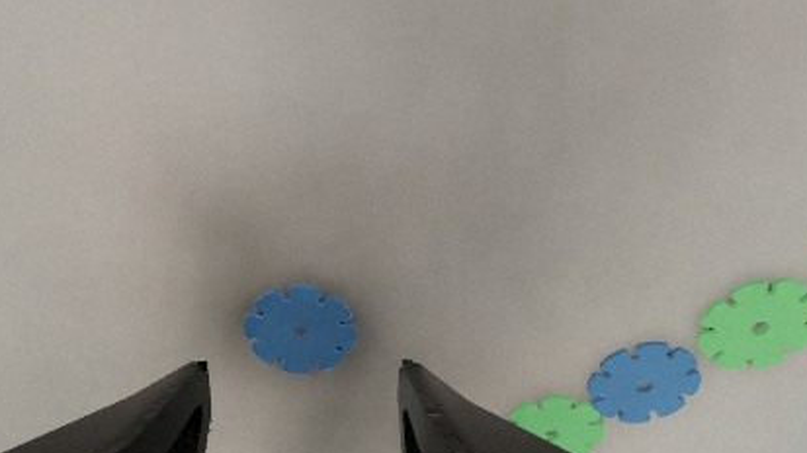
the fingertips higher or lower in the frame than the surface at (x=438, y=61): lower
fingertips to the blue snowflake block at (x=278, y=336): 2.8 centimeters
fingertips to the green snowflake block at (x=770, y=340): 13.6 centimeters
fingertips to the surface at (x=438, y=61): 8.6 centimeters
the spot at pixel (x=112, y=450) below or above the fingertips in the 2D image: below
